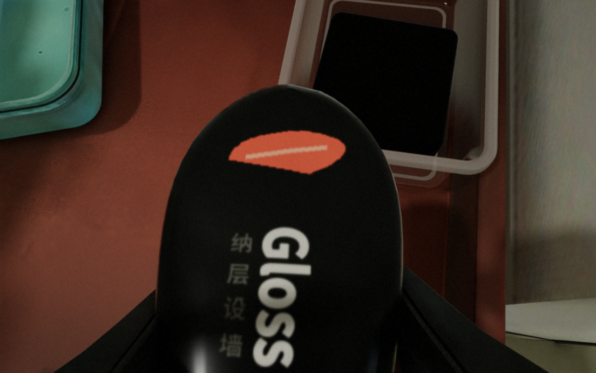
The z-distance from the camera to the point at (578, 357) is 59.5 cm.
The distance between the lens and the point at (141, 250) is 26.4 cm.
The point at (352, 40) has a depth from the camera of 27.4 cm.
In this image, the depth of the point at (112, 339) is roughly 6.7 cm.
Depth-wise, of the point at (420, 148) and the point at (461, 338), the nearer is the point at (461, 338).
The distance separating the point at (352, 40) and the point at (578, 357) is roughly 62.1 cm.
